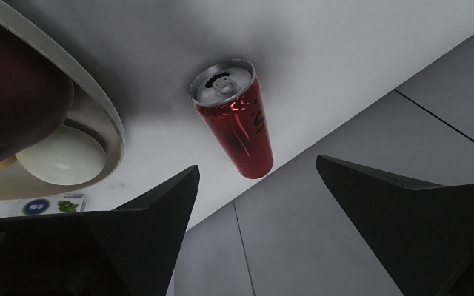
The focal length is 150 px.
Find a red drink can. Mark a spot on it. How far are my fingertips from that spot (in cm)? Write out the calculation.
Where the fingertips would meet: at (257, 167), depth ≈ 11.1 cm
Red drink can: at (230, 120), depth ≈ 11.5 cm
Forward = object depth - fingertip depth = 11.5 - 11.1 = 0.4 cm
Right of the fingertips ≈ -2.0 cm
Down from the fingertips ≈ -3.4 cm
Total distance = √(forward² + right² + down²) = √(0.4² + (-2.0)² + (-3.4)²) = 4.0 cm
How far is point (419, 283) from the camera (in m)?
0.055
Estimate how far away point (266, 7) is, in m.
0.113
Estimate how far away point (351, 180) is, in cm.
7.8
